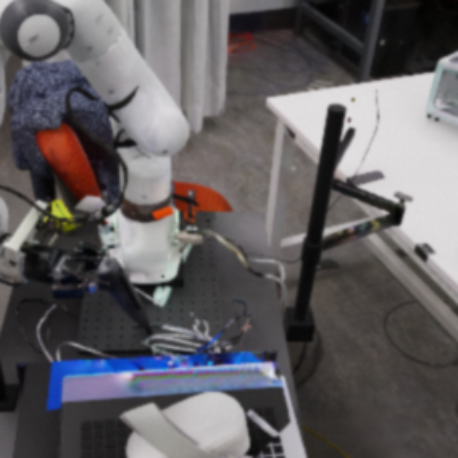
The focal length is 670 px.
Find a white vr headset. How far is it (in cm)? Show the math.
Pixel: (195, 449)
Endpoints: (127, 454), (248, 430)
Apparent size = √((248 − 127)² + (454 − 430)²) = 123 px
Physical size ≈ 18.2 cm
Distance from the camera = focal length × physical size ÷ apparent size = 670 × 18.2 ÷ 123 = 99.1 cm
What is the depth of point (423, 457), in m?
2.116
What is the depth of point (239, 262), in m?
1.633
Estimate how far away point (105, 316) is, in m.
1.441
